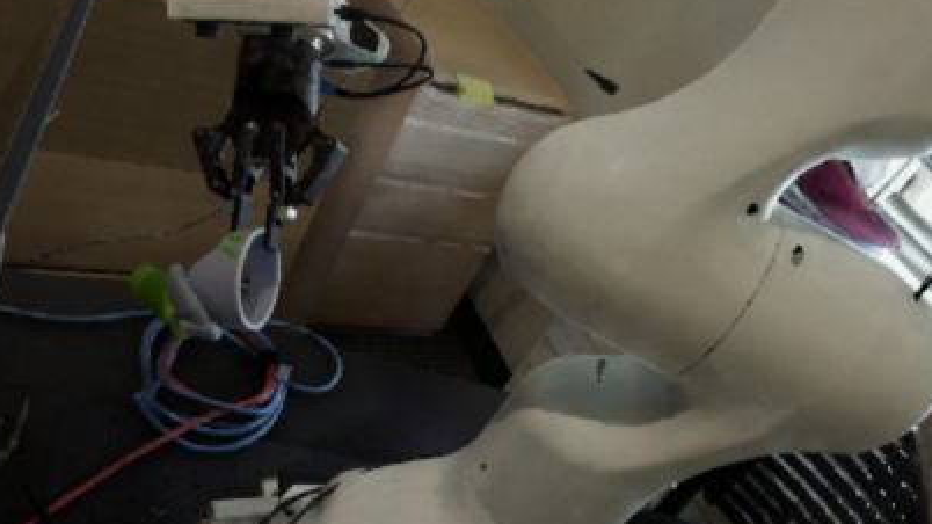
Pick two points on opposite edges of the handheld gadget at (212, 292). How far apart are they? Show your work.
Physical size: about 11.9 cm
Opposite edges: (153, 315), (280, 267)
Size in the image = sqrt((280 - 153)^2 + (315 - 267)^2) = 136 px
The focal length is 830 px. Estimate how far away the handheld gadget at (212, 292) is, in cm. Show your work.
Depth = focal length * physical size / size in the image = 830 * 11.9 / 136 = 72.6 cm
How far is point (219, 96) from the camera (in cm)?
124.2
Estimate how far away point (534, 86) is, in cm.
172.3
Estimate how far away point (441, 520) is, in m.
0.56
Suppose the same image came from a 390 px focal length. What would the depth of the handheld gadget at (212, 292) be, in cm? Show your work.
Depth = focal length * physical size / size in the image = 390 * 11.9 / 136 = 34.1 cm
